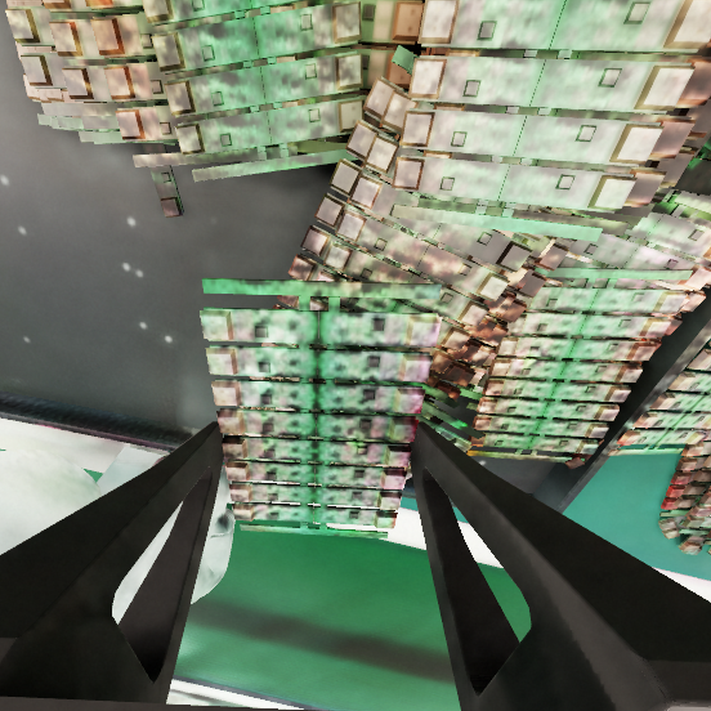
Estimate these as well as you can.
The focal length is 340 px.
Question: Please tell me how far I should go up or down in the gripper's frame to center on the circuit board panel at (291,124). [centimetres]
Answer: 9.3 cm up

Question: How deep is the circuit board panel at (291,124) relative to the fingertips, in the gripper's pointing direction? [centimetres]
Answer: 5.5 cm

